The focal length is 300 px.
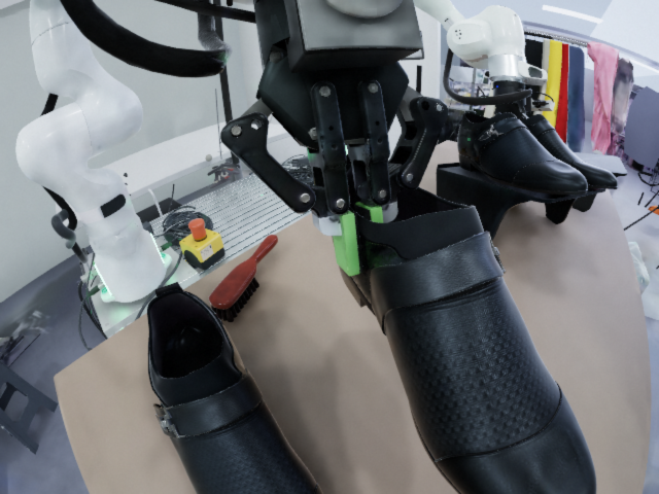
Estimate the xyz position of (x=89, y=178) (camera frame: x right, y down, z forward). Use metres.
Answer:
(-0.399, -0.114, 0.374)

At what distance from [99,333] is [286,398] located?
179.0 centimetres

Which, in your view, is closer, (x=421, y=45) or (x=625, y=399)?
(x=421, y=45)

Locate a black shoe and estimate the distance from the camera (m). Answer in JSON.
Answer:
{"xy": [481, 148], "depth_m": 0.404}

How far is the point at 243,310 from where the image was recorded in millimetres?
348

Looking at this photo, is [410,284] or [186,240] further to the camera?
[186,240]

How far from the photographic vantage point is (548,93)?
49.36 inches

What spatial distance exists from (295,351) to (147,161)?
119.5 centimetres

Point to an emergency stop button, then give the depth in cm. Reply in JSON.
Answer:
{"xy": [195, 249], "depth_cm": 59.8}

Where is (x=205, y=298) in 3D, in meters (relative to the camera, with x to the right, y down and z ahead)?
(-0.163, 0.068, 0.366)

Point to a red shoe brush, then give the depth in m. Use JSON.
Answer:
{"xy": [224, 302], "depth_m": 0.320}

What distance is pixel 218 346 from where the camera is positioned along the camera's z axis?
0.26 m

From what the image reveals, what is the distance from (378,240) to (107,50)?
0.18 m

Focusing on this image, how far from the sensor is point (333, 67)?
12.6 centimetres

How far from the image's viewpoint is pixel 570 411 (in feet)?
0.33

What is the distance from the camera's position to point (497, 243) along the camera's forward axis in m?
0.43

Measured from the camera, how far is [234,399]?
0.16 meters

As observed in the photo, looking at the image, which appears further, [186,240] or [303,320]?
[186,240]

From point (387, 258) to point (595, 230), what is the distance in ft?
2.01

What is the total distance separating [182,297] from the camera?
0.25 metres
